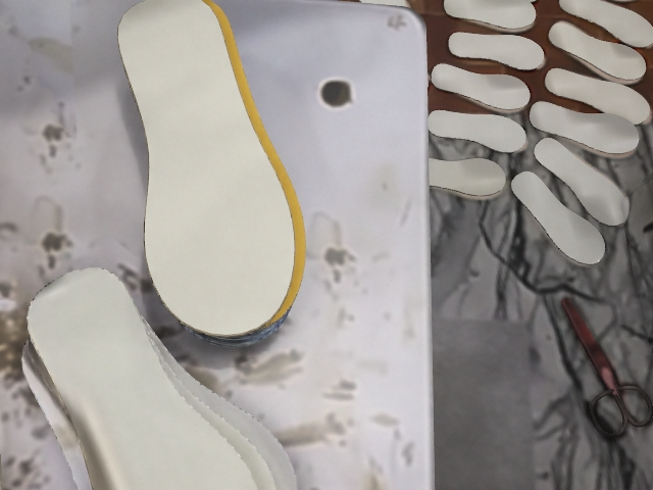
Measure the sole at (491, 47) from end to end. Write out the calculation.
Actual size ~ 18.3 cm
Endpoints: (449, 38), (543, 58)
Size in the image = sqrt((543 - 449)**2 + (58 - 38)**2) = 96 px
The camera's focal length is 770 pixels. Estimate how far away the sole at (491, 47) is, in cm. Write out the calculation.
Distance from the camera = focal length * actual size / size in the image = 770 * 18.3 / 96 = 146.8 cm
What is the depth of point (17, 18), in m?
0.469
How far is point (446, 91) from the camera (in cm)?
140.6
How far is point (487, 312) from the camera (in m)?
1.277
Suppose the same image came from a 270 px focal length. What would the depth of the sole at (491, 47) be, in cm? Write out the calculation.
Distance from the camera = focal length * actual size / size in the image = 270 * 18.3 / 96 = 51.5 cm
